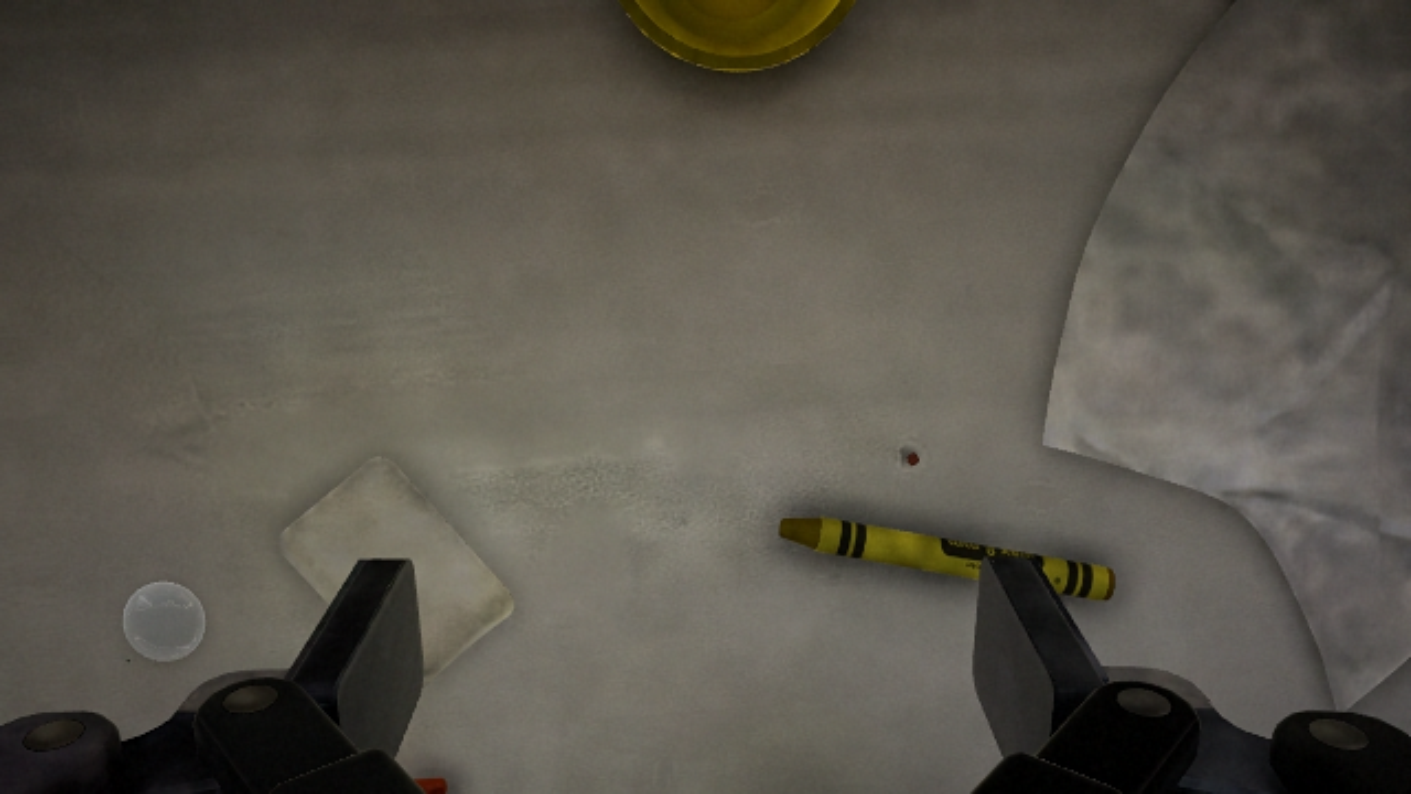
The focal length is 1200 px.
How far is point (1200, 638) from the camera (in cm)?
32.2
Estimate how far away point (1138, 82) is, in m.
0.299
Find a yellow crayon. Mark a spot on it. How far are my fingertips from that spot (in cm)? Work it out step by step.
Where the fingertips would meet: at (700, 579), depth ≈ 18.7 cm
Yellow crayon: at (1079, 576), depth ≈ 30.9 cm
Forward = object depth - fingertip depth = 30.9 - 18.7 = 12.2 cm
Right of the fingertips ≈ 9.7 cm
Down from the fingertips ≈ 1.8 cm
Total distance = √(forward² + right² + down²) = √(12.2² + 9.7² + 1.8²) = 15.7 cm
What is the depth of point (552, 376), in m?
0.307
